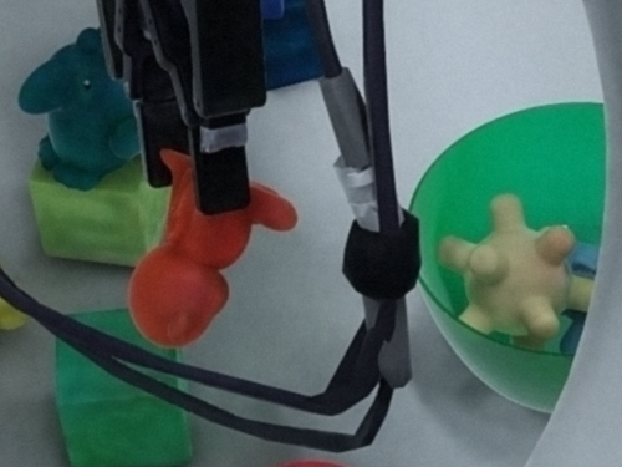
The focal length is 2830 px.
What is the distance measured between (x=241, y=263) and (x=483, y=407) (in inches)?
5.81

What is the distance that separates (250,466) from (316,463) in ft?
0.210

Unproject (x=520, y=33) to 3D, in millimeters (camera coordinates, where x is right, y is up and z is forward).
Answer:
(108, 103, 1456)

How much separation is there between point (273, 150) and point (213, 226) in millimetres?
255

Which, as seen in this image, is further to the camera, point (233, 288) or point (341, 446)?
point (233, 288)

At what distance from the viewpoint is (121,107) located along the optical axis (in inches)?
51.69

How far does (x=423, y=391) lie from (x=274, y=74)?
0.702 ft

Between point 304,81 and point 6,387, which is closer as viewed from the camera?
point 6,387

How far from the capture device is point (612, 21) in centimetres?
60.6

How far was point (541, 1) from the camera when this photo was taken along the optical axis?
4.823ft

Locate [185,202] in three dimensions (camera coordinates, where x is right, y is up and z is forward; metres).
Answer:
(-0.052, 0.013, 1.175)

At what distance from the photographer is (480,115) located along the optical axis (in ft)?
4.654

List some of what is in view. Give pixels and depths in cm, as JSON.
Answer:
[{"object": "knobbed ball", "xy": [510, 275], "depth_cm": 125.6}, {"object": "orange toy", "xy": [171, 272], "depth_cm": 116.7}]

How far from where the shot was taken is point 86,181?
1.328 m

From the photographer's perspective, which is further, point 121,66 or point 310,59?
point 310,59

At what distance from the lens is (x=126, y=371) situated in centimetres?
83.9

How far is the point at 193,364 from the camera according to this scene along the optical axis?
1324 millimetres

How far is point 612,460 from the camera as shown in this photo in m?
0.604
